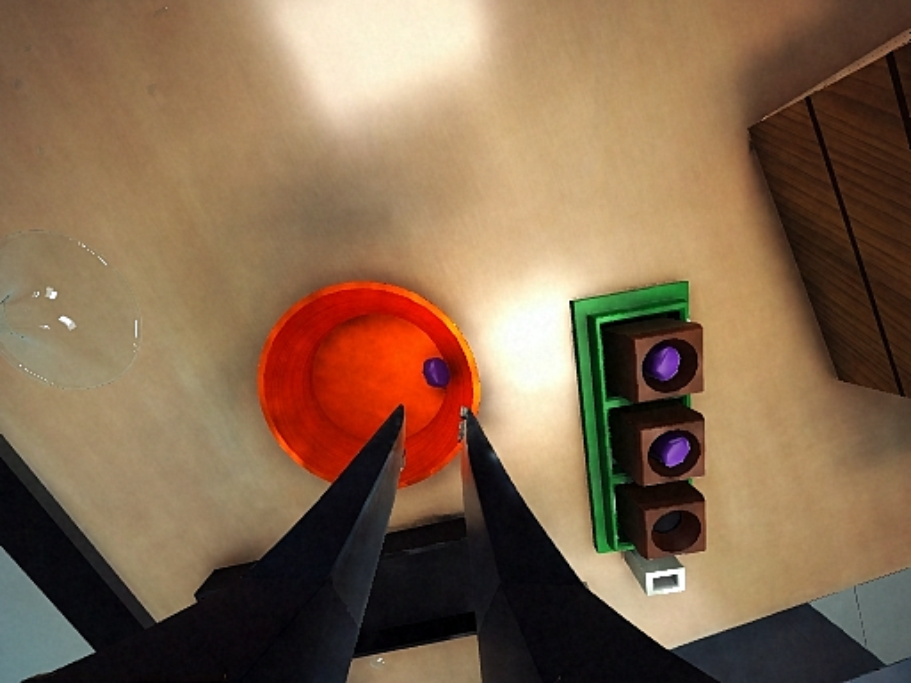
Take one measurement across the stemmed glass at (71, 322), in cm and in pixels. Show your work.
Actual size ~ 7.4 cm
Edge pixels: (71, 237), (71, 389)
Size in the image = 389 - 237 = 152 px
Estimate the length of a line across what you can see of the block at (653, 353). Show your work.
Actual size ~ 3.5 cm
Edge pixels: (651, 320), (657, 400)
Size in the image = sqrt((657 - 651)**2 + (400 - 320)**2) = 80 px
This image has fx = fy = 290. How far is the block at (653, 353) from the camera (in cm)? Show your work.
Depth = focal length * actual size / size in the image = 290 * 3.5 / 80 = 12.7 cm
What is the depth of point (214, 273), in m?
0.136
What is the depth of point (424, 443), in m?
0.142
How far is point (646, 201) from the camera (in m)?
0.132
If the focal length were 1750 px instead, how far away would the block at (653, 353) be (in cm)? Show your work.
Depth = focal length * actual size / size in the image = 1750 * 3.5 / 80 = 76.6 cm
